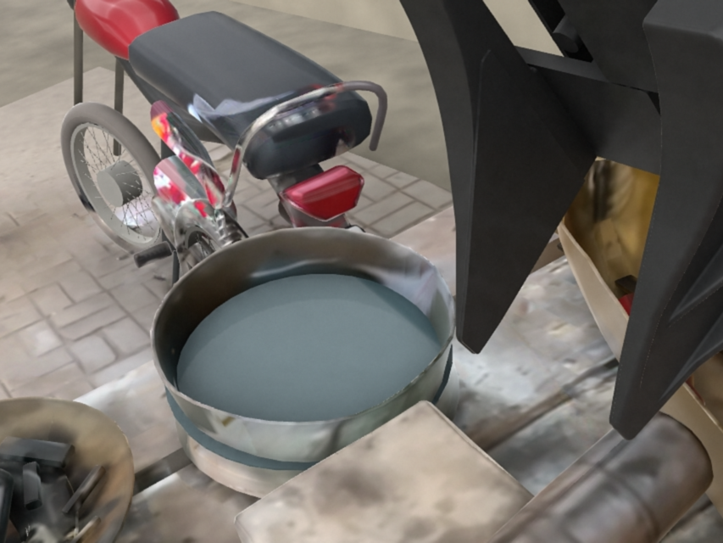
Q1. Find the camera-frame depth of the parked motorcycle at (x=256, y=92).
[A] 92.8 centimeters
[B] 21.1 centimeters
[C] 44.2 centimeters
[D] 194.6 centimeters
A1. [D]

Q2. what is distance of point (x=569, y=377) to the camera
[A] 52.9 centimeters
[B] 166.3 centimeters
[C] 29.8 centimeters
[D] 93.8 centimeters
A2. [A]

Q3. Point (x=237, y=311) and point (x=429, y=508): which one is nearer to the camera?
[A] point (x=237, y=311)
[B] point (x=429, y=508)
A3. [B]

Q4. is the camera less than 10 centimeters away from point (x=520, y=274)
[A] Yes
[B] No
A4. [B]

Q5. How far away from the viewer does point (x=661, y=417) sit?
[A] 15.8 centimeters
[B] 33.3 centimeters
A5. [B]

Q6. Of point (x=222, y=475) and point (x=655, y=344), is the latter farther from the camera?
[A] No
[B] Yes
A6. [A]

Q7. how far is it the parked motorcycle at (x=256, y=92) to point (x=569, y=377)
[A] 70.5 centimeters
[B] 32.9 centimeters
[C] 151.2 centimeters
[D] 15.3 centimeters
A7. [C]

